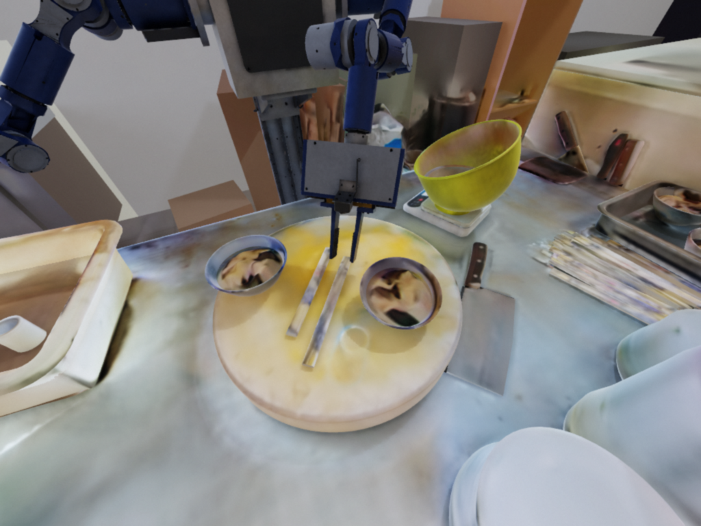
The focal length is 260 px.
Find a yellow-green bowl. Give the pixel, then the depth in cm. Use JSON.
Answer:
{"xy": [491, 172], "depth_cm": 48.2}

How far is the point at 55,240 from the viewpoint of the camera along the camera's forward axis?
0.487 m

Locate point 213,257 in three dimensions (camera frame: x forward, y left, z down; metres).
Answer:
(0.445, 0.233, -0.009)

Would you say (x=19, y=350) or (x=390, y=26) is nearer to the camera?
(x=19, y=350)

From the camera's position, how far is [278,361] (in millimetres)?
367

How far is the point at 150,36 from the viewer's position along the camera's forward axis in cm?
56.0

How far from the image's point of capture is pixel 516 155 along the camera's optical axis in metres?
0.488

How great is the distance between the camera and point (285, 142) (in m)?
1.027

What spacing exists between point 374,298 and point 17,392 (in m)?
0.494

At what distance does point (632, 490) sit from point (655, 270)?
50.6 centimetres

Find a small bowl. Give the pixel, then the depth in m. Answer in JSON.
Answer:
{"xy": [236, 275], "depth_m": 0.426}

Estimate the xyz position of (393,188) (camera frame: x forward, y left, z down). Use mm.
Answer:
(389, -64, -111)

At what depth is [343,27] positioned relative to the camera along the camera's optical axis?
13.81 inches

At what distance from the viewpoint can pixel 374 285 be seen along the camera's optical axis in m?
0.413

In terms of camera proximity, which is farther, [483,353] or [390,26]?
[390,26]

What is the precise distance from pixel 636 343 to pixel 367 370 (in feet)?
1.308

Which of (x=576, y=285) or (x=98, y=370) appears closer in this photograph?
(x=98, y=370)

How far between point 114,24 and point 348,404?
2.899ft

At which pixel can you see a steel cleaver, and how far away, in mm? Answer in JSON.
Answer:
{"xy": [489, 334], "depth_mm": 443}

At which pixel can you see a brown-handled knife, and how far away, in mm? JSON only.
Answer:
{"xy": [630, 157], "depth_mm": 706}

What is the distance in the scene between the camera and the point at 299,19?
0.612 m
